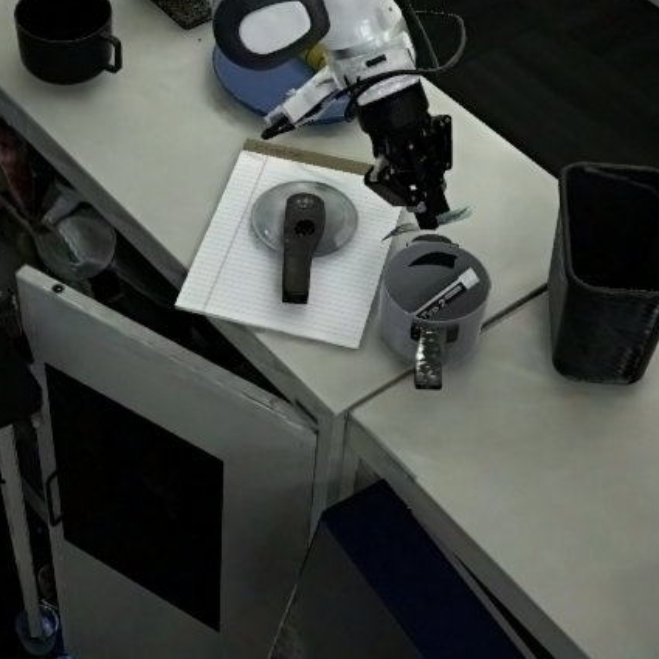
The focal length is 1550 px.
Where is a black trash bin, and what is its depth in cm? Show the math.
Pixel: (638, 248)
Edge pixels: (610, 384), (627, 164)
Apparent size = √((627 - 610)² + (384 - 164)²) = 221 px
Real size ≈ 24.3 cm
Distance = focal length × real size / apparent size = 1550 × 24.3 / 221 = 170.4 cm
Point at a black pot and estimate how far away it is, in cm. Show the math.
Pixel: (61, 20)
Edge pixels: (18, 45), (111, 22)
Apparent size = √((111 - 18)² + (45 - 22)²) = 96 px
Real size ≈ 12.5 cm
Distance = focal length × real size / apparent size = 1550 × 12.5 / 96 = 201.8 cm
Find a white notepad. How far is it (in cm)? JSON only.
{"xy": [239, 262], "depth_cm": 180.9}
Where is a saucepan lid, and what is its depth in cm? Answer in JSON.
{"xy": [332, 216], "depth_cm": 184.4}
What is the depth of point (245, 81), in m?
2.038
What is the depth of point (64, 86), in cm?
202.7
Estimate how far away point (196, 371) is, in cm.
179.1
